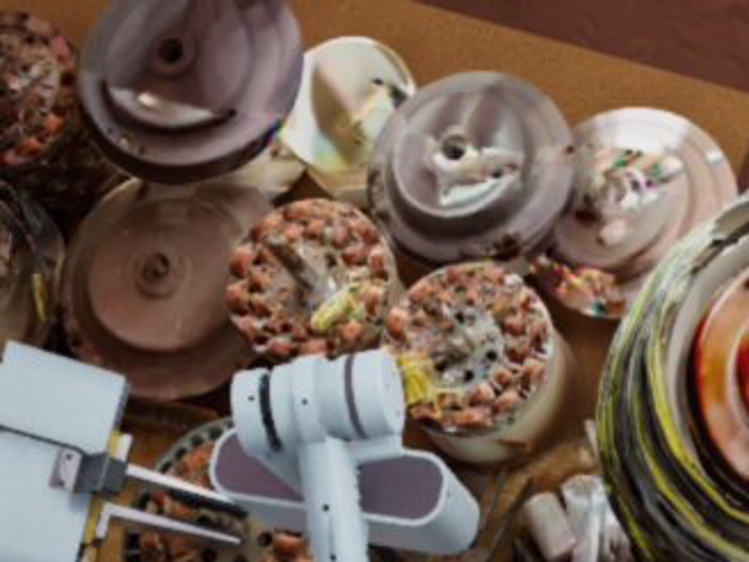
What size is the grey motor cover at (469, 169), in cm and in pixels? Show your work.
Actual size ≈ 14.7 cm
Edge pixels: (367, 177), (575, 162)
Apparent size = √((575 - 367)² + (177 - 162)²) = 209 px
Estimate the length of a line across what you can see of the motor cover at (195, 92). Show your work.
Actual size ≈ 16.6 cm
Edge pixels: (75, 92), (299, 92)
Apparent size = 299 - 75 = 224 px
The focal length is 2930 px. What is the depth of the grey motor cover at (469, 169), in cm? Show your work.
Distance from the camera = focal length · actual size / apparent size = 2930 · 14.7 / 209 = 206.1 cm
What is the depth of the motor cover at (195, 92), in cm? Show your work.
Distance from the camera = focal length · actual size / apparent size = 2930 · 16.6 / 224 = 217.1 cm
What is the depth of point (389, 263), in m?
2.022
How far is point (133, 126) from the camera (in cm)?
204.1
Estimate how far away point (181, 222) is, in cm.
211.0
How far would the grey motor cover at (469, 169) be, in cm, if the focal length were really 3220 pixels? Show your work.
Distance from the camera = focal length · actual size / apparent size = 3220 · 14.7 / 209 = 226.5 cm
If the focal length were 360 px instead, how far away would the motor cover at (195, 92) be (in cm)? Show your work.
Distance from the camera = focal length · actual size / apparent size = 360 · 16.6 / 224 = 26.7 cm
